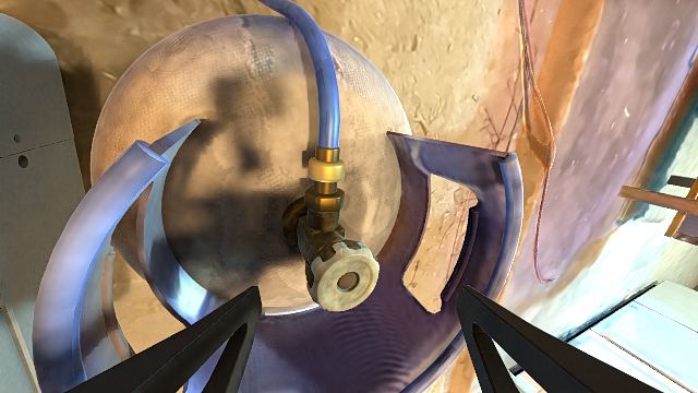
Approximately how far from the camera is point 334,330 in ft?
0.684

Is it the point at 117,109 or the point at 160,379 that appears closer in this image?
the point at 160,379

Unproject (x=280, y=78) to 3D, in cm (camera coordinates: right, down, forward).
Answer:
(-4.6, -7.9, 16.2)

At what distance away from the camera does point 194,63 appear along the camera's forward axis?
15.2 centimetres

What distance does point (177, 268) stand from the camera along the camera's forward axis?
0.557 feet

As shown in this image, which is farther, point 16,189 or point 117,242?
point 16,189

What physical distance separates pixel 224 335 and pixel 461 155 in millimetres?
143

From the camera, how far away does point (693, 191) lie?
1052 mm

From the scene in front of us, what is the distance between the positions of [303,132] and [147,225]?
0.105 metres

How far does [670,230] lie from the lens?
1.118m

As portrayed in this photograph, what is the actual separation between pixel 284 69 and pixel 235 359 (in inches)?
6.47

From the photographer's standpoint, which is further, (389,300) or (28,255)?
(28,255)

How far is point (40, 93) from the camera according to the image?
0.307 meters

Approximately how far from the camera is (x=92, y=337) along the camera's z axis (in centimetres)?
8.0

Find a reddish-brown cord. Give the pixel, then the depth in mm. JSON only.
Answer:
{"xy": [552, 147], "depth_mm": 810}

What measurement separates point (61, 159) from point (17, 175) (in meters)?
0.082

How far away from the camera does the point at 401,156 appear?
21.2 centimetres

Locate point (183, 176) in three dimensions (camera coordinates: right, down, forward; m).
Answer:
(-0.105, -0.013, 0.154)

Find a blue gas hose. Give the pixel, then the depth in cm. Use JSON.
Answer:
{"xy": [324, 80], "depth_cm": 13.1}
